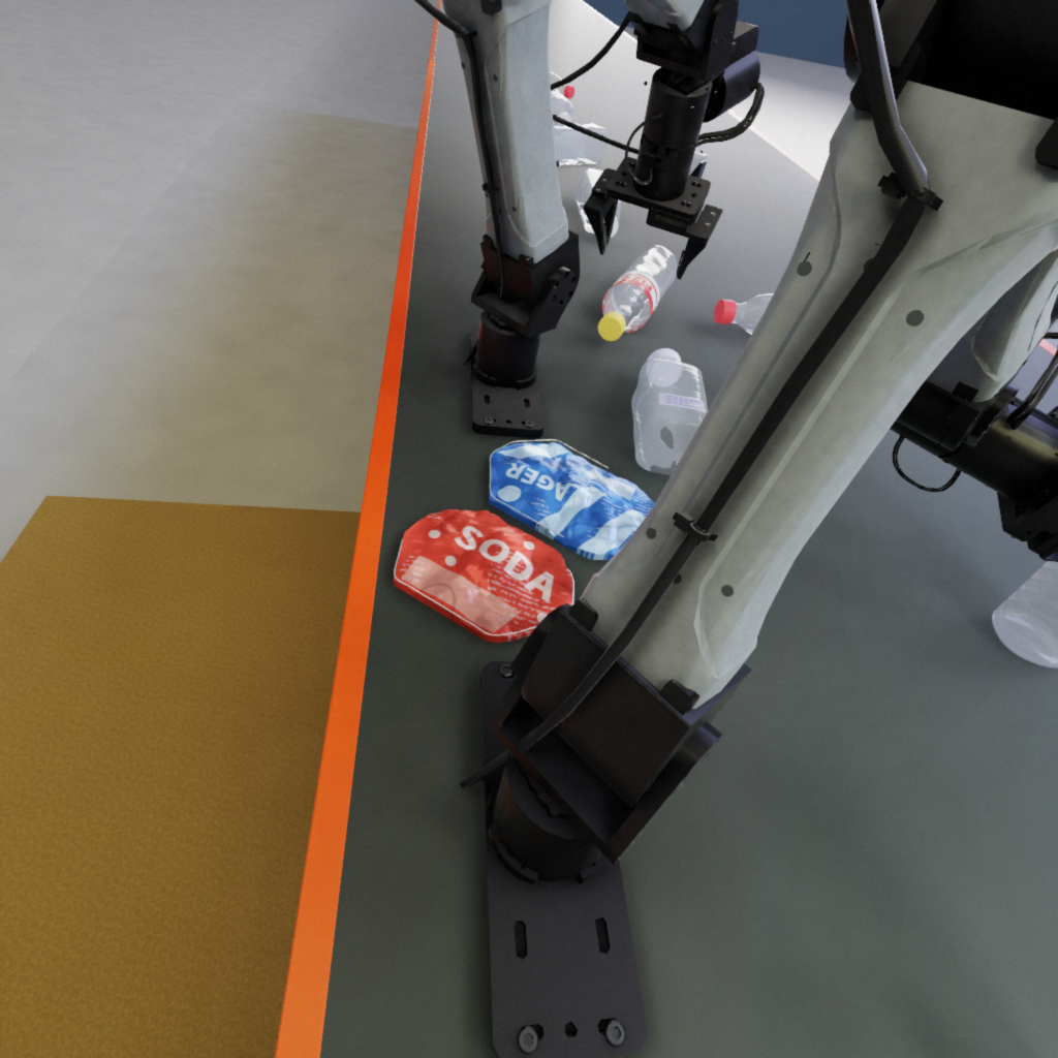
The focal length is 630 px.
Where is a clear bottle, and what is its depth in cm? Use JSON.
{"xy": [648, 271], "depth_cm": 80.8}
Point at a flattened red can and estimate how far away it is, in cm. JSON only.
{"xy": [484, 559], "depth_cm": 45.8}
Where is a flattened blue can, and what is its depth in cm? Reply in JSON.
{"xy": [527, 483], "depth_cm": 53.8}
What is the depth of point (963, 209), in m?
0.157
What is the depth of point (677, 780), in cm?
24.8
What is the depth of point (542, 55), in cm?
44.3
